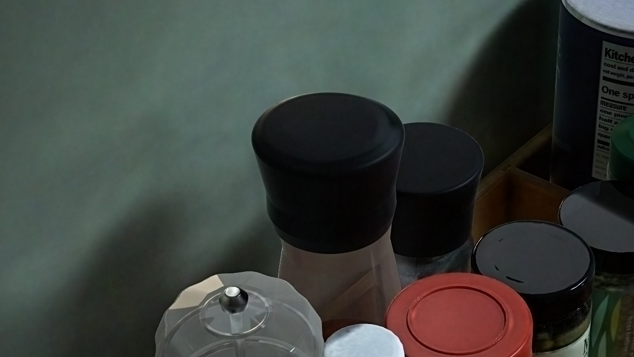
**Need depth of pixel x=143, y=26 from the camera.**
Roughly 523 mm from the viewpoint.

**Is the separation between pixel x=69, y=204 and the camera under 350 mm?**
no

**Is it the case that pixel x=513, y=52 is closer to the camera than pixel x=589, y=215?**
no

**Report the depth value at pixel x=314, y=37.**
Estimated at 591 mm.

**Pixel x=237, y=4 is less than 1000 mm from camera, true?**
yes

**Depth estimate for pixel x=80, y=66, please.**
Looks like 510 mm.

